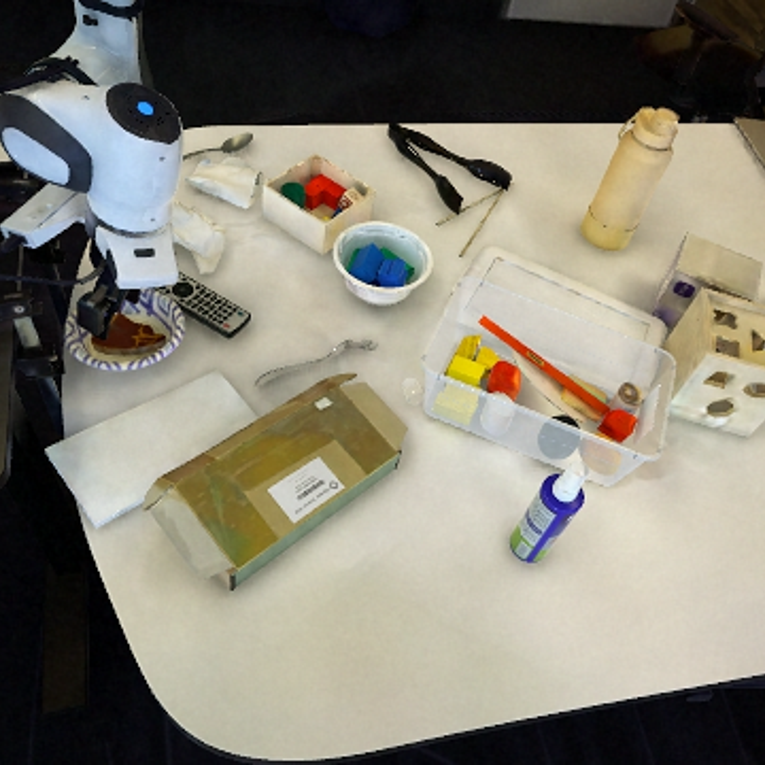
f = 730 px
A ruler laid along the brown cardboard package located at (266,498) would read about 31 centimetres.
The width of the brown cardboard package located at (266,498) is 15 centimetres.
In camera coordinates, the wooden shape sorter located at (704,370) has a depth of 103 centimetres.
The direct distance between the crumpled paper towel located at (198,236) and the wooden shape sorter located at (704,370) works out to 77 centimetres.
